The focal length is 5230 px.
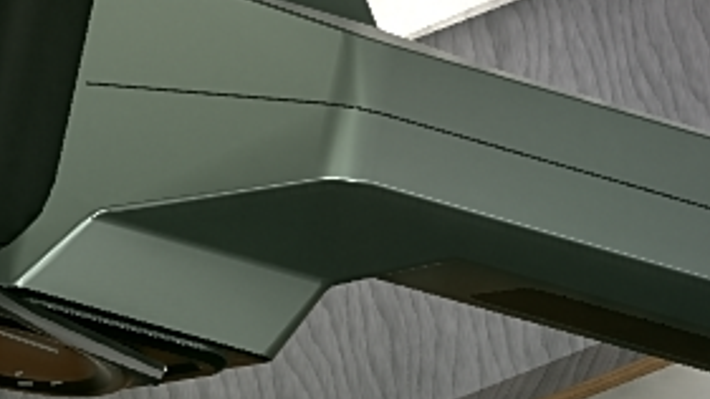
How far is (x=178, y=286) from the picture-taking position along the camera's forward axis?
105.1 cm

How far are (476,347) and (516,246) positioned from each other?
31.2 centimetres

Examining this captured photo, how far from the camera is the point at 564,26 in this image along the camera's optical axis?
4.516 feet

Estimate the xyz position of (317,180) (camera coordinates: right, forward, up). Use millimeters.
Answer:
(-7, 1034, 4)

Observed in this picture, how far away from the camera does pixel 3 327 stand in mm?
1057

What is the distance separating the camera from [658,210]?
3.455ft

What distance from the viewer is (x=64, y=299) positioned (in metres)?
1.047

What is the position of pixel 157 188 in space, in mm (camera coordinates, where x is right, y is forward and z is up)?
(-39, 1042, 2)

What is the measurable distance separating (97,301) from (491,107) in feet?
0.289

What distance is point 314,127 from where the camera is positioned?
40.85 inches

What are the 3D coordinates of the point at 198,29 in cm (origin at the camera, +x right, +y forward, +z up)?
(-3.1, 105.2, 3.4)

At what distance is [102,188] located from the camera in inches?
41.17

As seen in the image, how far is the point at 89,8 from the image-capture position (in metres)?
1.072

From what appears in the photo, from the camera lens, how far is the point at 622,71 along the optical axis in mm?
1365

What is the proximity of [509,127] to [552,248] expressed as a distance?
0.026m
